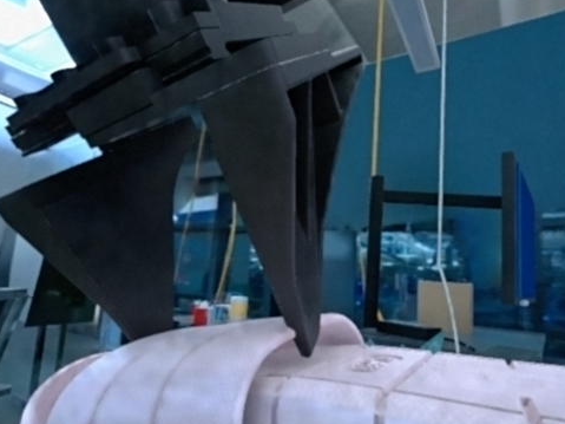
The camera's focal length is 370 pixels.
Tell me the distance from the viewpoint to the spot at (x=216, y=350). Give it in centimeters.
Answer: 9.5 centimetres.
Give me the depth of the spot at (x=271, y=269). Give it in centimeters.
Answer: 9.8 centimetres.
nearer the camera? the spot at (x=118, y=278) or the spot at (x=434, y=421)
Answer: The spot at (x=434, y=421).
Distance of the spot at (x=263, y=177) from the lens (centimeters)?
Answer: 8.7 centimetres.
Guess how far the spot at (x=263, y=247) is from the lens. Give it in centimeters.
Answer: 9.6 centimetres.
